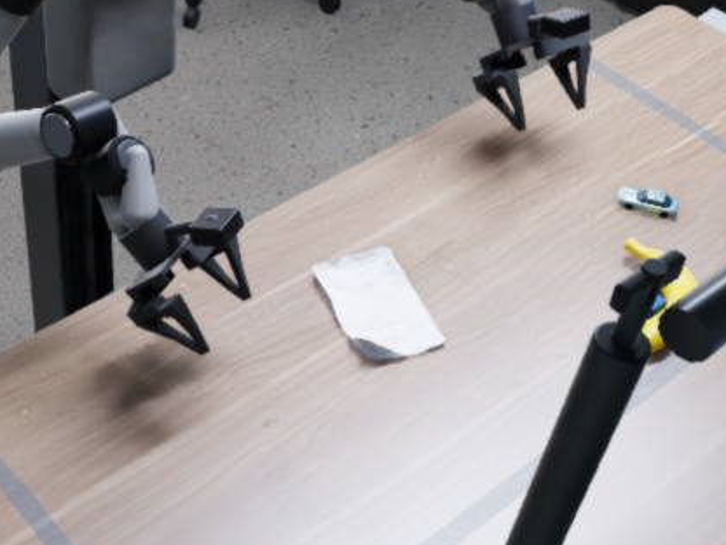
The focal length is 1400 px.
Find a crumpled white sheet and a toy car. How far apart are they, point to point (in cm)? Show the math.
Crumpled white sheet: pixel (391, 308), depth ≈ 160.6 cm
Toy car: pixel (664, 203), depth ≈ 171.2 cm
Gap in the image plane ≈ 37.2 cm
Depth gap = 171.2 - 160.6 = 10.6 cm
Straight-line distance = √(gap in the image plane² + depth gap²) = √(37.2² + 10.6²) = 38.7 cm
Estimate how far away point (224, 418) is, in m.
1.495
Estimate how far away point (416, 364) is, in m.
1.550
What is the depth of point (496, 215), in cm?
172.3
